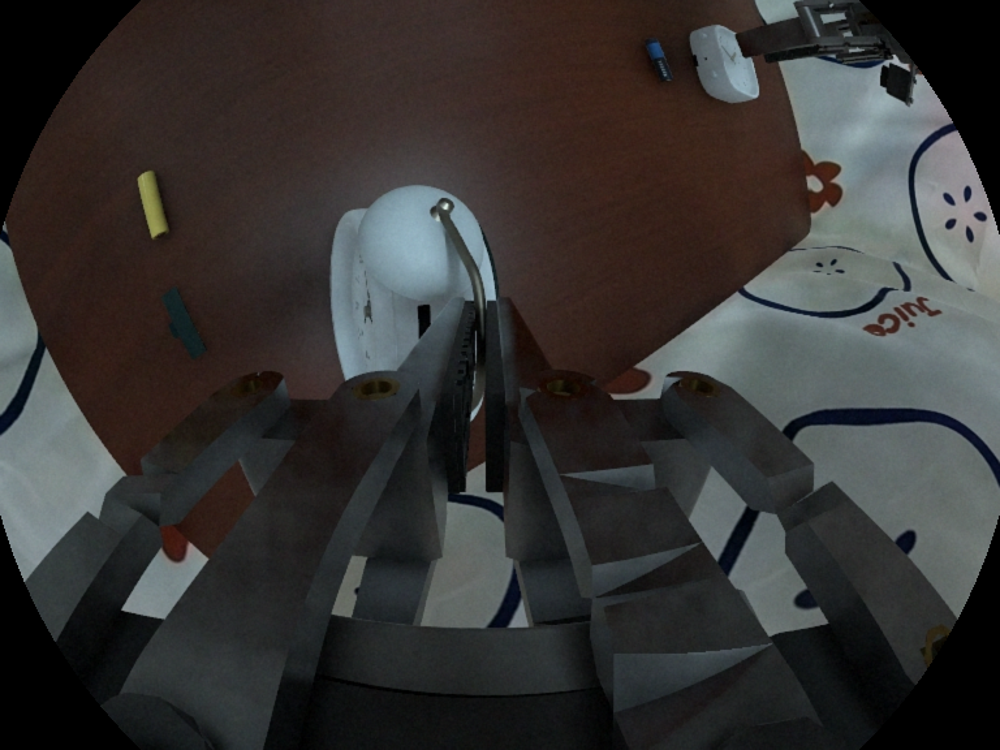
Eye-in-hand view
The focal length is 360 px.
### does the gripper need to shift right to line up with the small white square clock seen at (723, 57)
yep

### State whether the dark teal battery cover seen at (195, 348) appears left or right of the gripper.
Left, I think.

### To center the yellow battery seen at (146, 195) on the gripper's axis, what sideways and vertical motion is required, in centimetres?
Aligning the claw with the yellow battery seen at (146, 195) in the gripper's frame takes 23 centimetres left and 9 centimetres up.

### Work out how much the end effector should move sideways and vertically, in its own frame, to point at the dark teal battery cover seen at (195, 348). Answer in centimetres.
The alignment correction needed for the dark teal battery cover seen at (195, 348) in the gripper's frame is 21 centimetres left and 3 centimetres down.

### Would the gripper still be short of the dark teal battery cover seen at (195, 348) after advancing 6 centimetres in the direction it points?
yep

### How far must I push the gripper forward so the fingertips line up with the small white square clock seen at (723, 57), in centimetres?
The small white square clock seen at (723, 57) is 22 centimetres ahead.

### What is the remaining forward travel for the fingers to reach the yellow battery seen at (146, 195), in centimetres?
The yellow battery seen at (146, 195): 7 centimetres.

